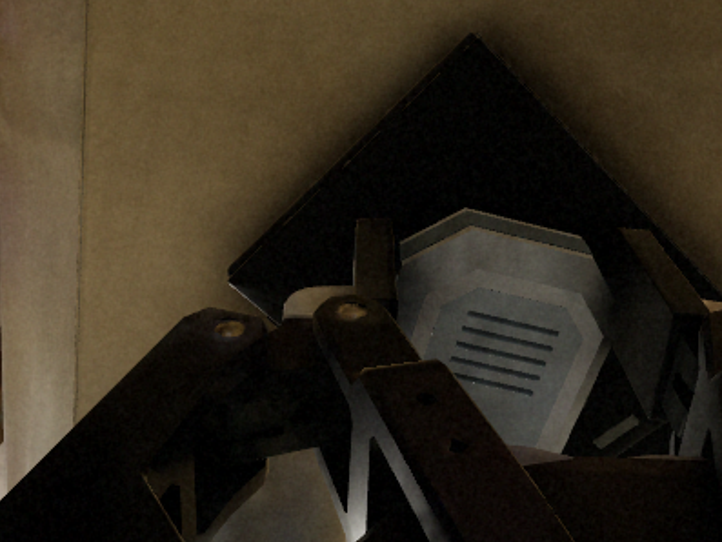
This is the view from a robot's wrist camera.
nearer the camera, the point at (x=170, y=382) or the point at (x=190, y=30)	point at (x=170, y=382)
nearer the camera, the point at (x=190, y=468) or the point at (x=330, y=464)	point at (x=190, y=468)
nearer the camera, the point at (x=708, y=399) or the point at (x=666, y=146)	point at (x=708, y=399)
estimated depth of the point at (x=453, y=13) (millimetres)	173
